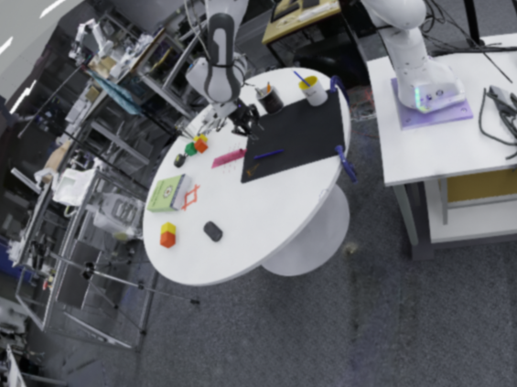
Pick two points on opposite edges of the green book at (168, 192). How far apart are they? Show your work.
True size ~ 19.6 cm
Edges: (161, 212), (176, 175)
Size in pixels = sqrt((176 - 161)**2 + (212 - 175)**2) = 40 px
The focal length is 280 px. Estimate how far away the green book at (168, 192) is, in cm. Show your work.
Distance from the camera = focal length * true size / size in pixels = 280 * 19.6 / 40 = 137.2 cm
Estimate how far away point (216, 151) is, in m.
1.302
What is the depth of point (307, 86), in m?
1.017
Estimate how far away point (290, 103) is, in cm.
113.2
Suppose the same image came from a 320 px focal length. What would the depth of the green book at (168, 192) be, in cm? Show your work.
Distance from the camera = focal length * true size / size in pixels = 320 * 19.6 / 40 = 156.8 cm
